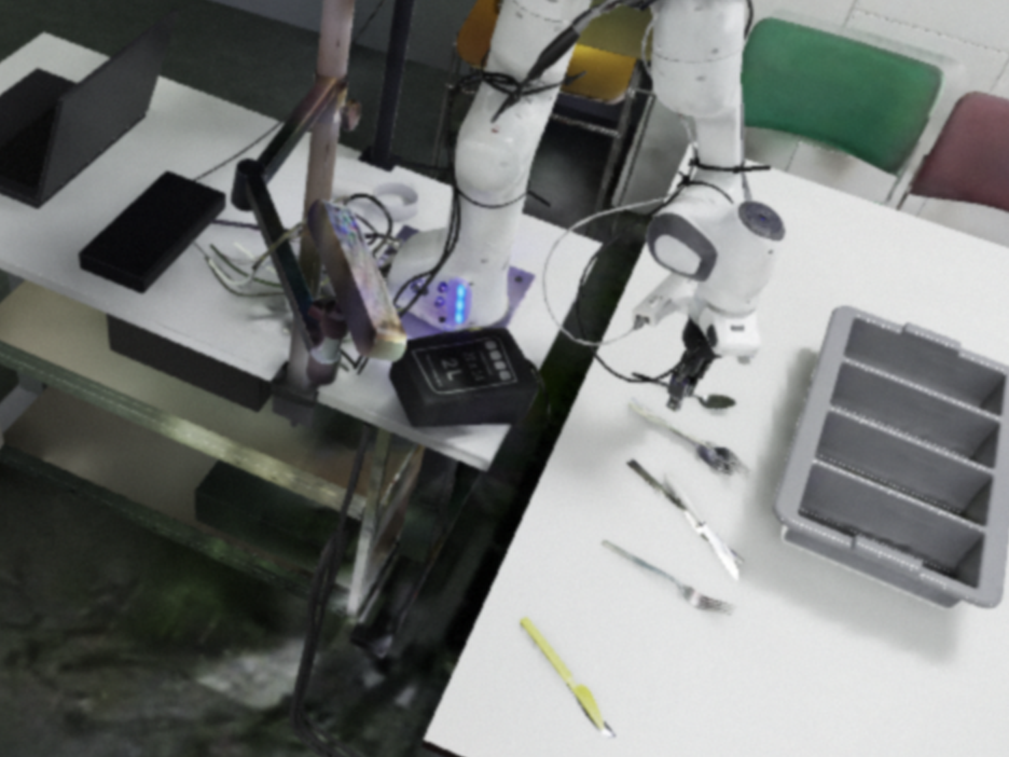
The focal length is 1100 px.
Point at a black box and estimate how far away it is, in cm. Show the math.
Location: (452, 383)
Edges: (392, 382), (540, 374)
Apparent span = sqrt((540 - 392)^2 + (382 - 374)^2) = 148 px
Real span ≈ 23.7 cm
Distance from the camera = focal length * real span / apparent span = 1100 * 23.7 / 148 = 176.1 cm
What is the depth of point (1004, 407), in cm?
175.1
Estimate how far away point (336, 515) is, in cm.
219.5
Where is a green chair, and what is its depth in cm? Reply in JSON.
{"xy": [845, 99], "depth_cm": 267.8}
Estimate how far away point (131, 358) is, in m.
2.083
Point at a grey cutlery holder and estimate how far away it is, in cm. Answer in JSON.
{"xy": [933, 476], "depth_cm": 169.5}
